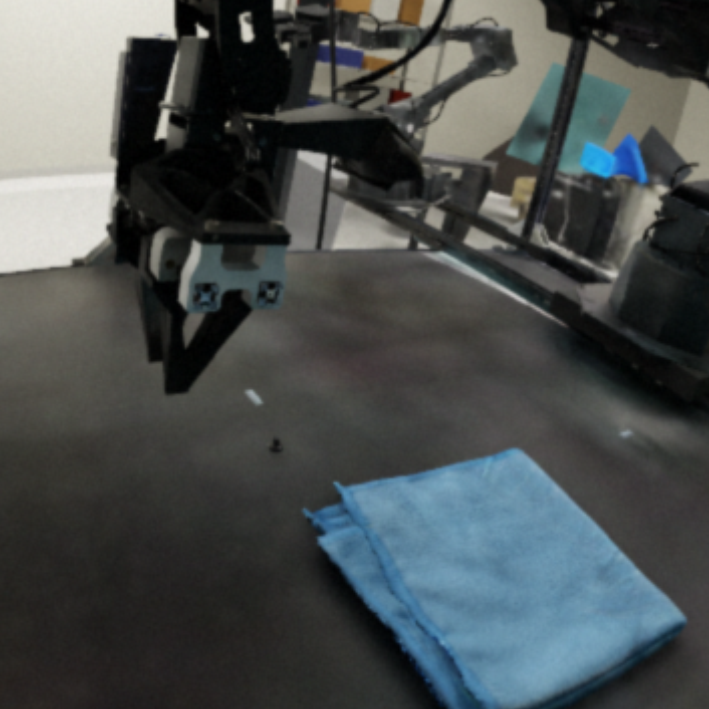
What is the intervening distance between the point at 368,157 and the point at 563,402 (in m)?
0.281

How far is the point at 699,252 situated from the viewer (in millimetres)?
541

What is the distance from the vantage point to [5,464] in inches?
11.85

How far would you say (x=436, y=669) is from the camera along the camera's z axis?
0.758 feet

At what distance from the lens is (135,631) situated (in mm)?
229

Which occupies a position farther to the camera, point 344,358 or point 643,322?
point 643,322

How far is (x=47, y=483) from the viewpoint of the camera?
29.7cm

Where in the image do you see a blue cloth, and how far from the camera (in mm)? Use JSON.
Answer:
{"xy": [468, 541], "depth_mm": 307}

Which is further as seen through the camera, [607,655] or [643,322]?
[643,322]

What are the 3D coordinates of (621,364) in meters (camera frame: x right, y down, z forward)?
(0.275, 0.006, 0.600)

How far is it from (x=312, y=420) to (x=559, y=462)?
0.173 m

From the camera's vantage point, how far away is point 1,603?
0.729ft

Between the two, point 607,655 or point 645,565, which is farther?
point 645,565

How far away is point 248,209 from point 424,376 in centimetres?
25.8

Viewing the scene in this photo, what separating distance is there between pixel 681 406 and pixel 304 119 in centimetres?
44.5

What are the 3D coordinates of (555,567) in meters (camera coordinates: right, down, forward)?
(0.107, 0.110, 0.301)

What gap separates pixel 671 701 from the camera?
238 mm

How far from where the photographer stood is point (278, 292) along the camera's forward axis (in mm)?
269
